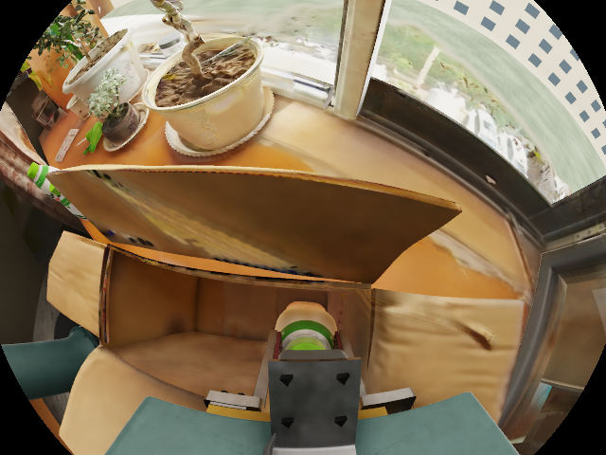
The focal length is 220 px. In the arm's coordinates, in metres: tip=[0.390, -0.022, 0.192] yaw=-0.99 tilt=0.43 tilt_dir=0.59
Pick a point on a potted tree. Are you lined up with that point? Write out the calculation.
Potted tree: at (207, 110)
Where the gripper would land: (305, 313)
Gap right in the image ≈ -0.139 m
Gap up in the image ≈ 0.269 m
Image right, in the arm's axes = (cos(yaw), sin(yaw)) = (cos(-0.99), sin(-0.99)) = (0.549, -0.836)
Image up, in the arm's axes = (-sin(yaw), cos(yaw)) = (0.836, 0.549)
Move = gap right × image right + gap up × image up = -0.139 × (0.549, -0.836) + 0.269 × (0.836, 0.549) = (0.149, 0.264) m
Target = tip + move = (0.390, -0.022) + (0.149, 0.264) = (0.539, 0.242) m
Length of the move = √(0.149² + 0.264²) = 0.303 m
Lined up (within 0.02 m)? 0.303 ≥ 0.02, so no
